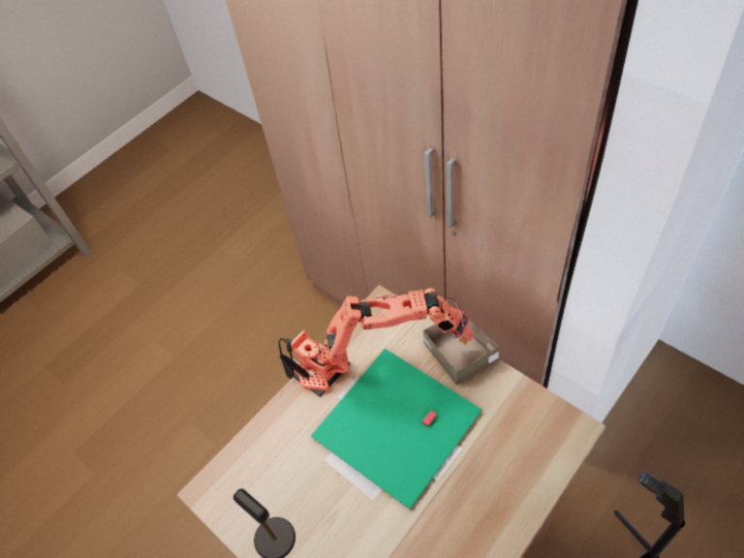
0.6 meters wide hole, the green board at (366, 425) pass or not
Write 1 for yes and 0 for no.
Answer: 1
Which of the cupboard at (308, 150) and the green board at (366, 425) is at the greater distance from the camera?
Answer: The cupboard
